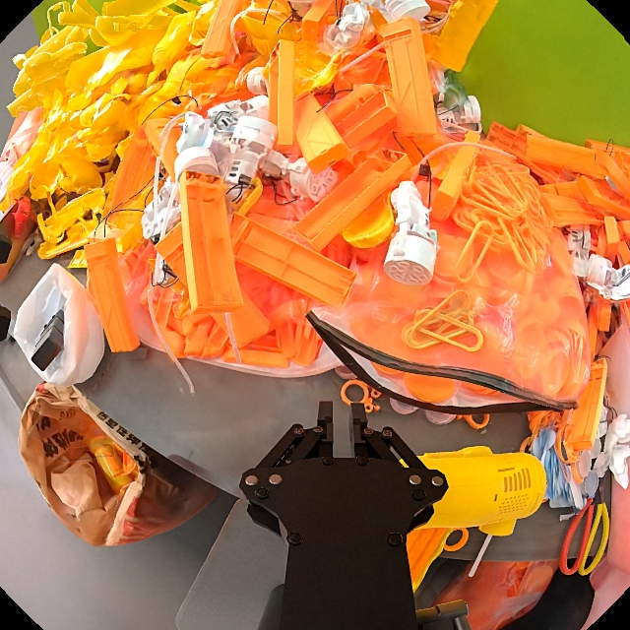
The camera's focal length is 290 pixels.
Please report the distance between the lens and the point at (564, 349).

182mm

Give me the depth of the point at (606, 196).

187mm

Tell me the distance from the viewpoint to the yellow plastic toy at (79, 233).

344mm

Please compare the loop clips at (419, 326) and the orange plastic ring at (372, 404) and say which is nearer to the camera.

the loop clips

